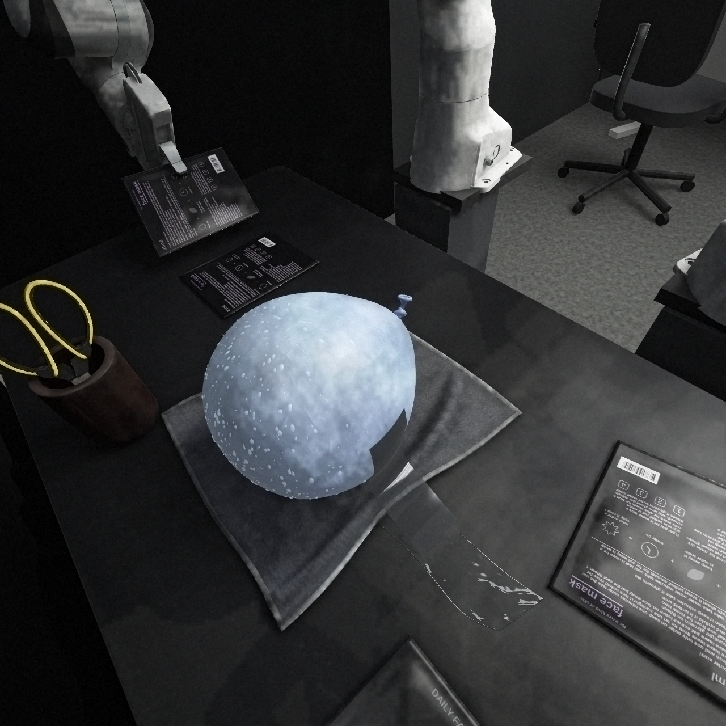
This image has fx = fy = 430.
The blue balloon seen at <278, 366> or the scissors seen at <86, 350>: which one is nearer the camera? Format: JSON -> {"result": "blue balloon"}
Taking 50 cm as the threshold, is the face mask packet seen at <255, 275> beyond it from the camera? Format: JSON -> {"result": true}
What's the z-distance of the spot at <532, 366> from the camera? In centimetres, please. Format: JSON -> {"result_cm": 51.1}
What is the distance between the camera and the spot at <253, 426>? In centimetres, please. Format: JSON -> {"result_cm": 30.8}
